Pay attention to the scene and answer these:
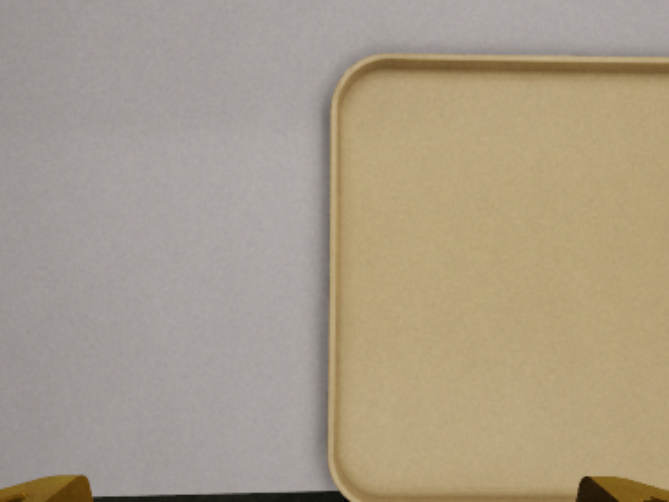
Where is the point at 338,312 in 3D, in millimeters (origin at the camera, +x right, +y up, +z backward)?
(2, -36, -319)

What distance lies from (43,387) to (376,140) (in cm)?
24.7

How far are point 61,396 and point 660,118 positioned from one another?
0.394 meters

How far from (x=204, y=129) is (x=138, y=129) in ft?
0.129

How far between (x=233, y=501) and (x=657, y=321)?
35.98 inches

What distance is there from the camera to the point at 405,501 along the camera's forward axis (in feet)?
1.047

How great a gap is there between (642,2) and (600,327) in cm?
19.7

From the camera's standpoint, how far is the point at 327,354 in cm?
32.8

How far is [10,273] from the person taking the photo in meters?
0.323

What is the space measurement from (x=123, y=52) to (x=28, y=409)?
22.1 centimetres

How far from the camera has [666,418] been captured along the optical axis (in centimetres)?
32.8

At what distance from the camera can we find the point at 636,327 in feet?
1.073

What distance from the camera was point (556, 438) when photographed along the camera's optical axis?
0.327m

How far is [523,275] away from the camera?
326mm

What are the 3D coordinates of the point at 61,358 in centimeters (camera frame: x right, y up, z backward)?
(-16.3, -6.4, -32.4)

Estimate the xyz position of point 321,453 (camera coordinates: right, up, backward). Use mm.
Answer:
(-8, -121, -328)

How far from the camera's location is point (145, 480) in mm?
326

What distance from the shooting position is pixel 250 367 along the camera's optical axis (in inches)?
12.87
